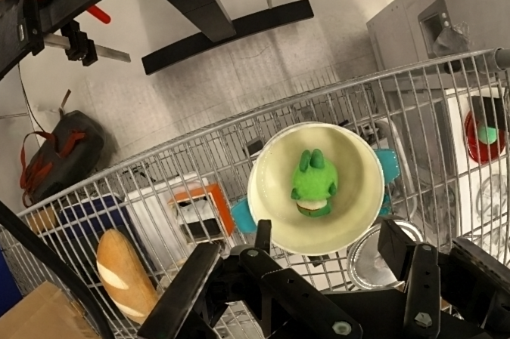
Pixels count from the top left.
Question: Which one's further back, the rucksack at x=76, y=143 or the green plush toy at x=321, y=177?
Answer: The rucksack.

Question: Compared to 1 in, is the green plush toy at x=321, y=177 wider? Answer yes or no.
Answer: Yes.

